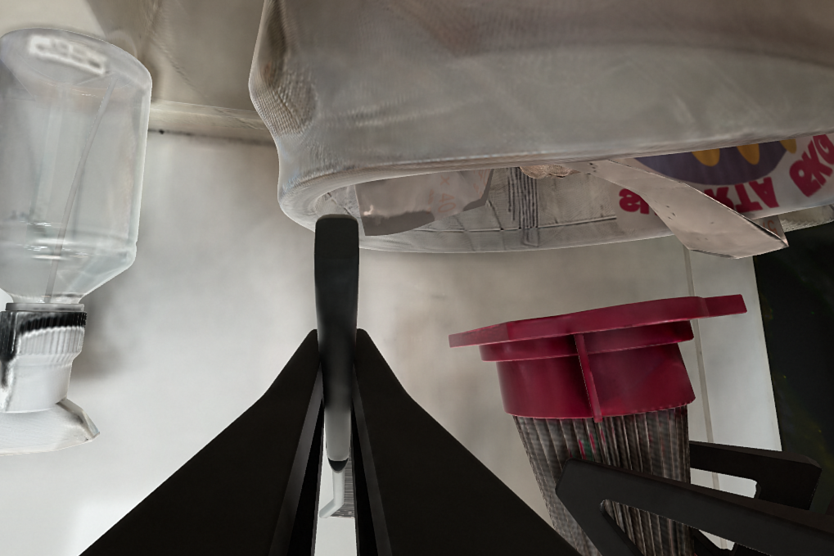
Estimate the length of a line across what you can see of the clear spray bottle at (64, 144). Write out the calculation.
Actual span ~ 13.4 cm
Endpoints: (36, 302), (85, 35)
Span in the image = sqrt((85 - 36)**2 + (302 - 35)**2) = 271 px
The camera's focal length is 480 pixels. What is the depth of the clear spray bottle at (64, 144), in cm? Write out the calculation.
Distance = focal length * actual span / span in the image = 480 * 13.4 / 271 = 23.7 cm
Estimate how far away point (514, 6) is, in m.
0.144
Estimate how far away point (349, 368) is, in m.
0.090
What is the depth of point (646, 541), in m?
0.171
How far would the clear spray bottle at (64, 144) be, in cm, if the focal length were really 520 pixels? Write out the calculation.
Distance = focal length * actual span / span in the image = 520 * 13.4 / 271 = 25.7 cm
